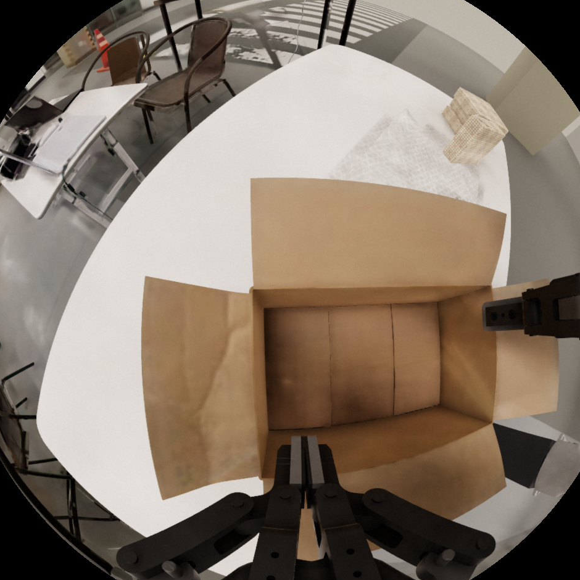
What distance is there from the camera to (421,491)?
0.110 m

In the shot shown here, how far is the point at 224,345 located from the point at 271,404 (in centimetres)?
12.6

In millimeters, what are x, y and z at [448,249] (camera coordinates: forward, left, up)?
(147, -121, 31)

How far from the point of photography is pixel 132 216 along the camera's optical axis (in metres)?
0.266

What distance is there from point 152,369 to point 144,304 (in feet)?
0.110

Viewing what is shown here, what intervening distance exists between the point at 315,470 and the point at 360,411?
174mm

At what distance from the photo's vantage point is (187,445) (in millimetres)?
107

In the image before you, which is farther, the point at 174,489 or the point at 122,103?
the point at 122,103

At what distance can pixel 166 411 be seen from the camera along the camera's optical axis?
0.102 meters

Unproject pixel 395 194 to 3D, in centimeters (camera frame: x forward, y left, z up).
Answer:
(13.1, -6.8, 6.2)

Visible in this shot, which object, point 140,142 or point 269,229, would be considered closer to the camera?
point 269,229

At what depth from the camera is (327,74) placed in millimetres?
355

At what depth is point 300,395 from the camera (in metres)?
0.230

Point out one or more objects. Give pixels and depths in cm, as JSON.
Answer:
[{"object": "beige plaid box", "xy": [466, 140], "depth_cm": 25.0}]

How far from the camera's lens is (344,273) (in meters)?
0.152

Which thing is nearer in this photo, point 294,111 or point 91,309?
point 91,309

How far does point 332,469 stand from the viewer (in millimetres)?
85

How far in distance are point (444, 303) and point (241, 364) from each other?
246 mm
